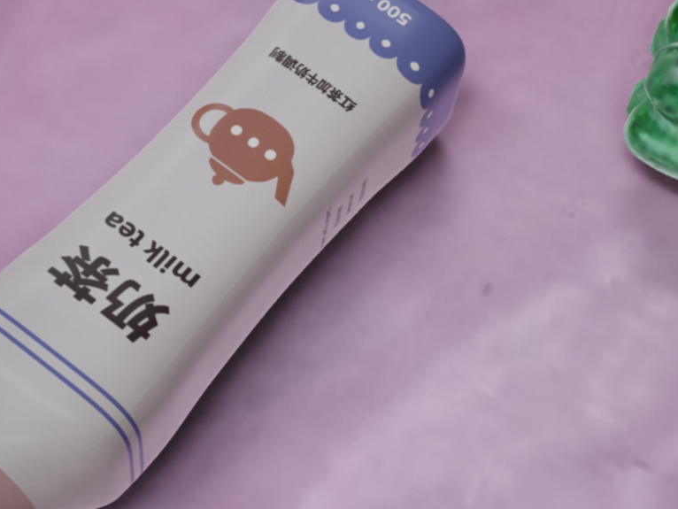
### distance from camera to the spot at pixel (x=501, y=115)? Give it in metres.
0.529m

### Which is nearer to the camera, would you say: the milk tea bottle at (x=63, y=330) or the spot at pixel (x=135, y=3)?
the milk tea bottle at (x=63, y=330)

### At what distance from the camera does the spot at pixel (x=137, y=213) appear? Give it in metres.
0.436m

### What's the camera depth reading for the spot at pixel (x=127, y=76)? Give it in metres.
0.522m

